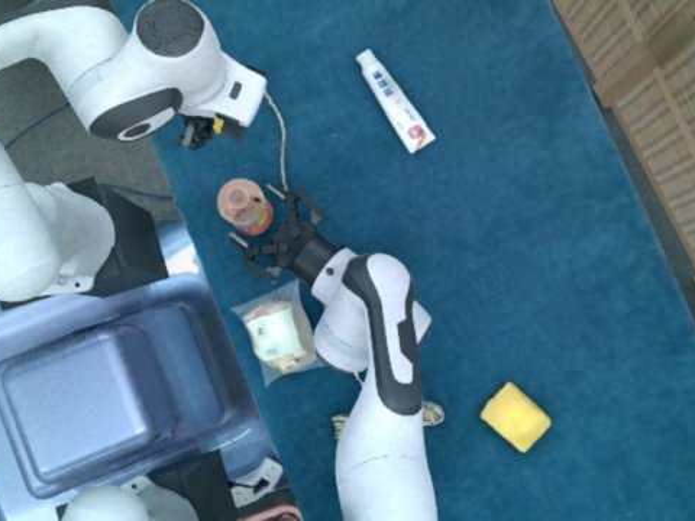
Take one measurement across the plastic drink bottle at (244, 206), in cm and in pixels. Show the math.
True size ≈ 6.4 cm
Edges: (230, 221), (261, 191)
Size in pixels = √((261 - 230)² + (221 - 191)²) = 43 px
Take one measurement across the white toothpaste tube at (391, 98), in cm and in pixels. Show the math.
True size ≈ 16.0 cm
Edges: (369, 65), (423, 146)
Size in pixels = √((423 - 369)² + (146 - 65)²) = 97 px
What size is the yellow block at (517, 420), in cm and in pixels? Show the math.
True size ≈ 9.5 cm
Edges: (493, 397), (537, 438)
Size in pixels = √((537 - 493)² + (438 - 397)²) = 60 px
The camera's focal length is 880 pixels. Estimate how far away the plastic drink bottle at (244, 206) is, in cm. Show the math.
Distance = focal length · true size / size in pixels = 880 · 6.4 / 43 = 131.0 cm
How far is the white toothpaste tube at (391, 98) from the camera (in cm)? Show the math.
Distance = focal length · true size / size in pixels = 880 · 16.0 / 97 = 145.2 cm
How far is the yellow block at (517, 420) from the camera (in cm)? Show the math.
Distance = focal length · true size / size in pixels = 880 · 9.5 / 60 = 139.3 cm
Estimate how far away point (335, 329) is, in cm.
118.5
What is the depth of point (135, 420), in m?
1.399
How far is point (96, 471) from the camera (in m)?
1.467
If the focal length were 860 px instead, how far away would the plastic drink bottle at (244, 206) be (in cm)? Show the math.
Distance = focal length · true size / size in pixels = 860 · 6.4 / 43 = 128.0 cm
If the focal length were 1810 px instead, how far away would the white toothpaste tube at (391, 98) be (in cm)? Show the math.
Distance = focal length · true size / size in pixels = 1810 · 16.0 / 97 = 298.6 cm
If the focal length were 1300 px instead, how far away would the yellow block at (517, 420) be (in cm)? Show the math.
Distance = focal length · true size / size in pixels = 1300 · 9.5 / 60 = 205.8 cm
